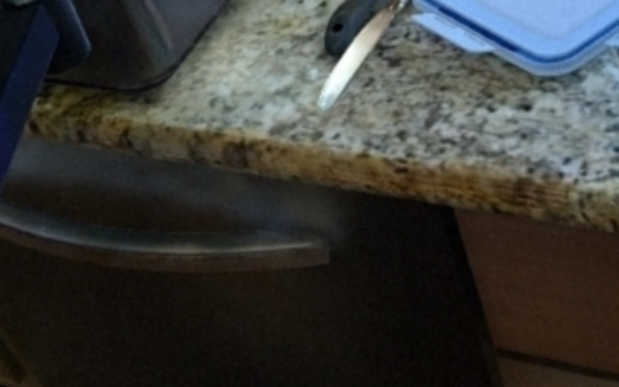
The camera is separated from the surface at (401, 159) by 83.5 cm.
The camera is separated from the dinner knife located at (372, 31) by 94.1 cm.
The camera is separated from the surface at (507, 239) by 86.3 cm.
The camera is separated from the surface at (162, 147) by 93.4 cm.
